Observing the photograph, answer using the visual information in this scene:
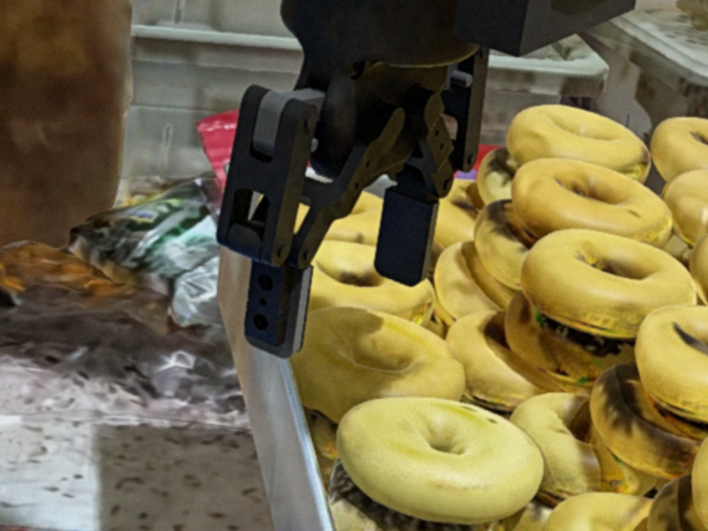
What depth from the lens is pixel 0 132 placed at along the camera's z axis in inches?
50.90

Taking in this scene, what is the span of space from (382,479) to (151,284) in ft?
1.89

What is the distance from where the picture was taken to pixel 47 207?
4.348 ft

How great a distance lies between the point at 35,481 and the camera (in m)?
1.09

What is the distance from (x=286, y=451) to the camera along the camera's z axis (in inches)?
30.67

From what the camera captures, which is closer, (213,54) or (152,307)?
(152,307)

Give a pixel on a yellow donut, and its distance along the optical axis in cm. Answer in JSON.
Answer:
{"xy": [469, 476], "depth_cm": 71.4}

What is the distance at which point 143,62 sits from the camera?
1388 mm

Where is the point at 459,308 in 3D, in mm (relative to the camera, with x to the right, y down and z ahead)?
(50, 20, 881)

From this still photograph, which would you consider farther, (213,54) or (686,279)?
(213,54)

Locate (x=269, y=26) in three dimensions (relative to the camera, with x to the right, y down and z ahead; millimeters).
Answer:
(-64, -181, 1415)

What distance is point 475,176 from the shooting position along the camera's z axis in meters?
1.45

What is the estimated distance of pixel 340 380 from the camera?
780mm

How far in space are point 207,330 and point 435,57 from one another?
601 millimetres

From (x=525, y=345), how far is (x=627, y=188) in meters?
0.12

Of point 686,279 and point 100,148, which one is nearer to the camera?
point 686,279

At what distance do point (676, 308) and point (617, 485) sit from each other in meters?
0.08

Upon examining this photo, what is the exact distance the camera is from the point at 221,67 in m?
1.38
